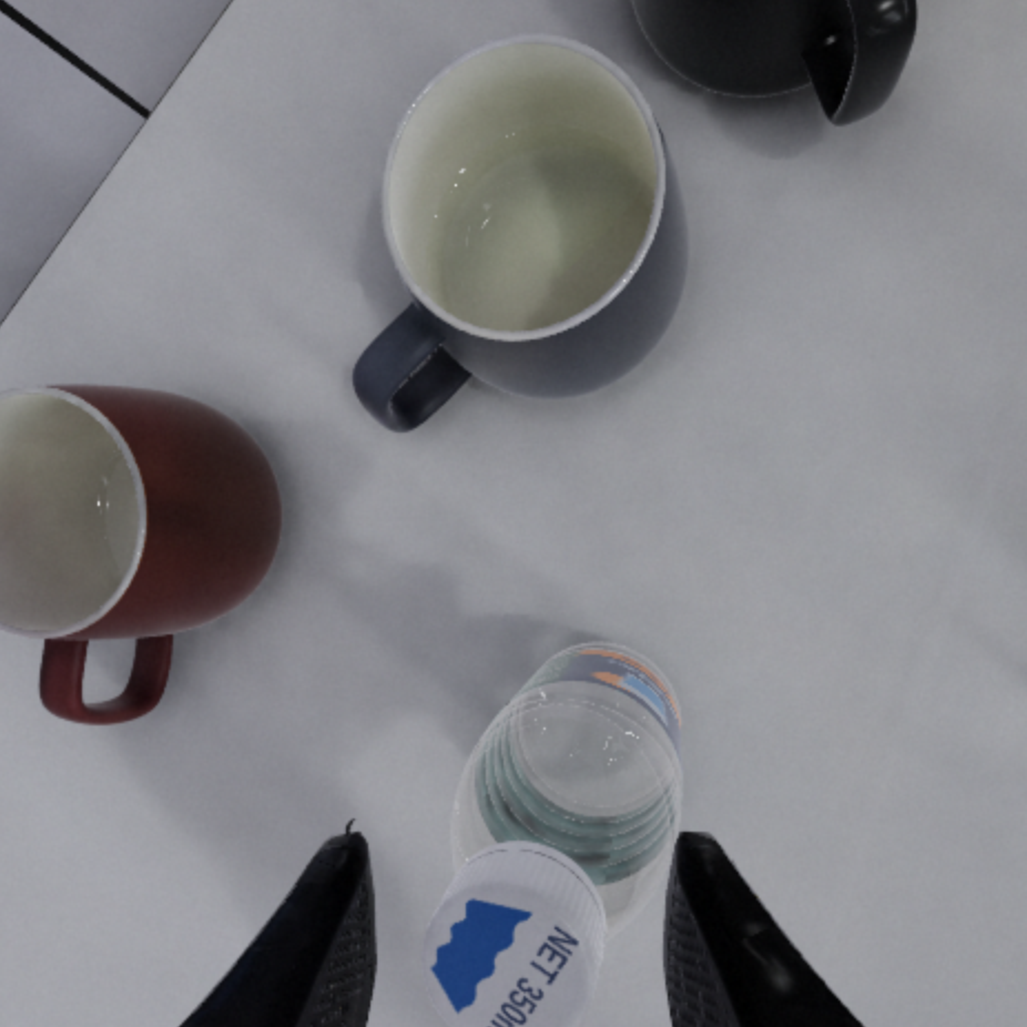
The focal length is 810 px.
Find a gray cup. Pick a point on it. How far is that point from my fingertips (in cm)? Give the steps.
Where the fingertips would meet: at (520, 887), depth ≈ 11.5 cm
Gray cup: at (560, 280), depth ≈ 27.4 cm
Forward = object depth − fingertip depth = 27.4 − 11.5 = 15.9 cm
Right of the fingertips ≈ 1.4 cm
Down from the fingertips ≈ -14.3 cm
Distance = √(forward² + right² + down²) = √(15.9² + 1.4² + (-14.3)²) = 21.4 cm
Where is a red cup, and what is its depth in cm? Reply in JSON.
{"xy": [87, 478], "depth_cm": 32.9}
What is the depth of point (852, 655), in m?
0.291
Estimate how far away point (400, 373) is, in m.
0.242
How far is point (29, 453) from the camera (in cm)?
29.6
